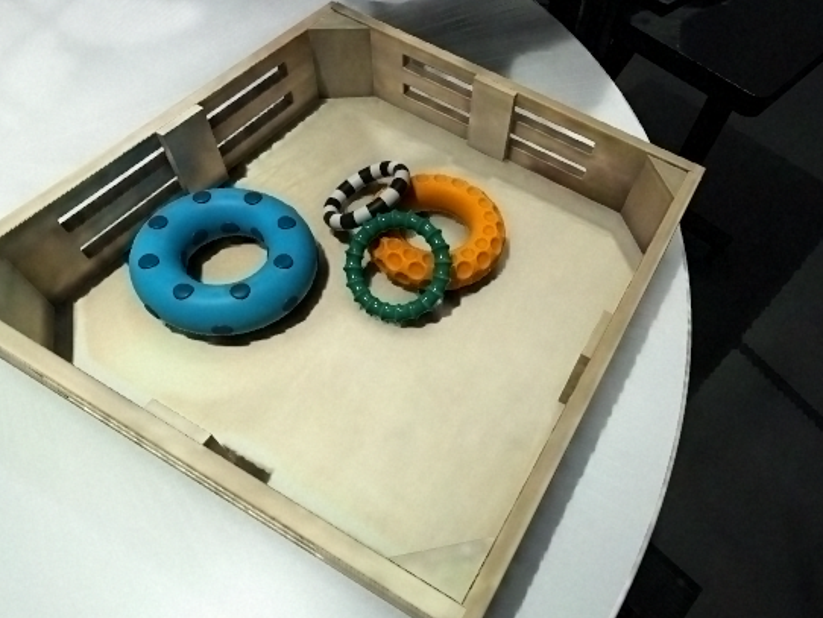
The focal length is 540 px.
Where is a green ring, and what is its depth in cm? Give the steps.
Location: (351, 260)
Edges: (373, 314), (421, 218)
Span in pixels = sqrt((421 - 373)**2 + (314 - 218)**2) = 107 px
True span ~ 6.0 cm
Distance = focal length * true span / span in pixels = 540 * 6.0 / 107 = 30.3 cm
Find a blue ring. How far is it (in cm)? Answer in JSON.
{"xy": [298, 257], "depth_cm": 29.4}
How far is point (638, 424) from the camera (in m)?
0.30
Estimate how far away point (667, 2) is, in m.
0.57
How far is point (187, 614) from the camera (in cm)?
23.0
